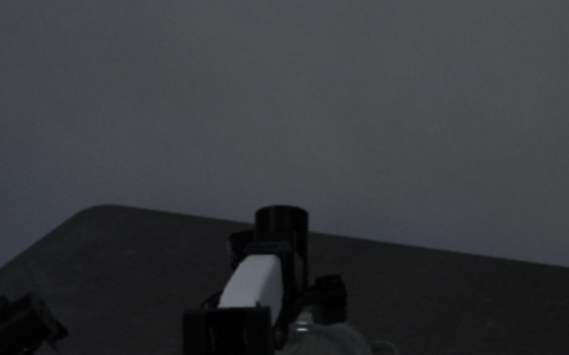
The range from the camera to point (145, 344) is 2.7 m.
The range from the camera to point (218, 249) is 2.9 m.
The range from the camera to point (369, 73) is 2.8 m.
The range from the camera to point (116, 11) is 3.0 m.
